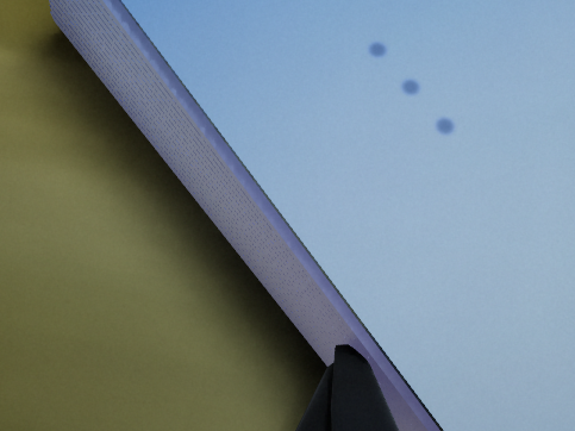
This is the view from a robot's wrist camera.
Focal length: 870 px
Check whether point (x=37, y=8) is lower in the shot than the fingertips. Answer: Nope.
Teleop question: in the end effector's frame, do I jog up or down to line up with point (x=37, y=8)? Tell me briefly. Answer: It's up in the gripper's frame.
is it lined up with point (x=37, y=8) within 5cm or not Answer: nope
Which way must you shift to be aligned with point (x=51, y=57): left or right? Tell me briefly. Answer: Left for point (x=51, y=57).
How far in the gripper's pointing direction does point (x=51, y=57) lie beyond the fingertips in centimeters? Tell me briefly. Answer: 6.4cm along the approach axis.
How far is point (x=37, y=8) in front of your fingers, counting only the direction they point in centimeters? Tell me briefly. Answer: Point (x=37, y=8) is 7.6cm ahead.
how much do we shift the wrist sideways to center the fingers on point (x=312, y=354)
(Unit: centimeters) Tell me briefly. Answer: 0.5cm to the left.
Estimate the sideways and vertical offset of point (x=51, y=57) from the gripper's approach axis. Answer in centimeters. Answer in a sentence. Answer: It's 5.5cm to the left and 1.8cm up in the gripper's frame.
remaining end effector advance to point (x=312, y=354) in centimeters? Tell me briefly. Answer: About 1.3cm.
